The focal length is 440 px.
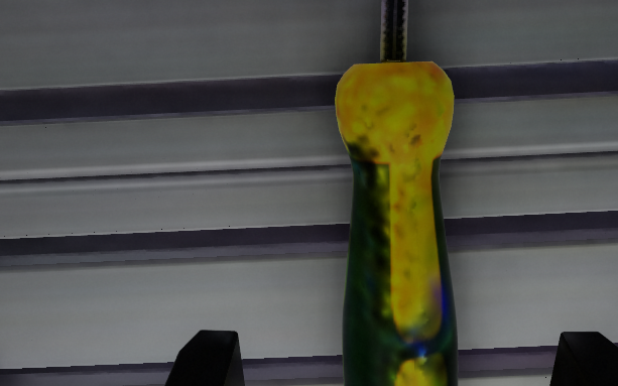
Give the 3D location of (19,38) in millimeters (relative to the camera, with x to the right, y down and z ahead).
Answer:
(-71, -39, 115)

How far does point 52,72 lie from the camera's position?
0.116 metres

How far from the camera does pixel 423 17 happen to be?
10.1 cm

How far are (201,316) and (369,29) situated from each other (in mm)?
91

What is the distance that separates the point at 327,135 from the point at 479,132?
39 millimetres

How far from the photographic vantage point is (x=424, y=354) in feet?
0.319

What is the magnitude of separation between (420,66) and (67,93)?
9.8cm

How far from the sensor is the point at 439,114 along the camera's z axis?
85 mm

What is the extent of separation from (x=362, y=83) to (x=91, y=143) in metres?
0.076

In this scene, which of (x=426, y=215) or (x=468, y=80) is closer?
(x=426, y=215)

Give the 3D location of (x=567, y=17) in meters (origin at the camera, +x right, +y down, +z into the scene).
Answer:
(0.063, -0.043, 0.097)

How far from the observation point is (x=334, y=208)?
119 mm

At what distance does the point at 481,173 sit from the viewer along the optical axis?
4.37 inches

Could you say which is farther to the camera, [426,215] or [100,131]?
[100,131]

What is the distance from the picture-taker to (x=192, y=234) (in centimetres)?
13.6

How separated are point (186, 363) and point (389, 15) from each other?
0.075 metres

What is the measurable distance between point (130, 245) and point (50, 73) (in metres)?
0.052

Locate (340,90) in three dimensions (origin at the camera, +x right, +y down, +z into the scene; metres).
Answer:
(0.007, -0.022, 0.091)

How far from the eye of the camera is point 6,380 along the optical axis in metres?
0.157

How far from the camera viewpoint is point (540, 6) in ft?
0.317
